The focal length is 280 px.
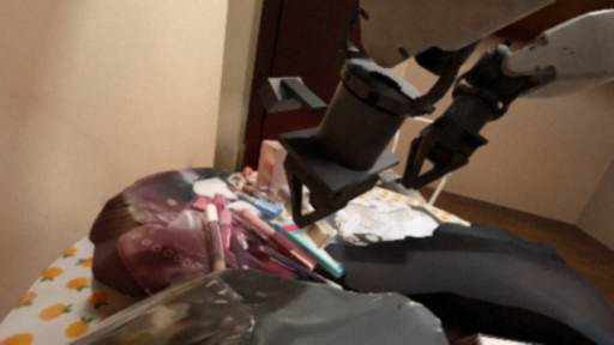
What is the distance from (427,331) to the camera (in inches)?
8.30

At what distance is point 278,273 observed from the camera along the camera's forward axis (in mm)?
364

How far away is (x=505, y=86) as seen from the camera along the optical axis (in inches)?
15.76

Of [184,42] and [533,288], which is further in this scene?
[184,42]

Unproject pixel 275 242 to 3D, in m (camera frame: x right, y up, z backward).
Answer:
(-0.044, -0.098, -0.387)

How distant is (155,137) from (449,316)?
1.222 meters

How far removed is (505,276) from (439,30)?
0.342 m

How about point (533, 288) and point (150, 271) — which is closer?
point (150, 271)

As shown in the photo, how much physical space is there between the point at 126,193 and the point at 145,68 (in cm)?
85.3

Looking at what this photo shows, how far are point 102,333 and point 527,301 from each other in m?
0.391

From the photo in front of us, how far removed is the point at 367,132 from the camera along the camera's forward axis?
198mm

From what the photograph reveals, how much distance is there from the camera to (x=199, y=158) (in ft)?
5.171

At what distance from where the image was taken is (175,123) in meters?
1.295

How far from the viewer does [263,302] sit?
25.6cm

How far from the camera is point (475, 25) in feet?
0.332

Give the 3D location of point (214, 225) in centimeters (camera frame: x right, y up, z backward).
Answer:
(-11.9, -6.9, -35.8)

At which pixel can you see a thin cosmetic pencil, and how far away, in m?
[327, 282], 0.364 m

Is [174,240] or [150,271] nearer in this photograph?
[150,271]

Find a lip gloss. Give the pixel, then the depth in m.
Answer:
(211, 227), 0.356 m
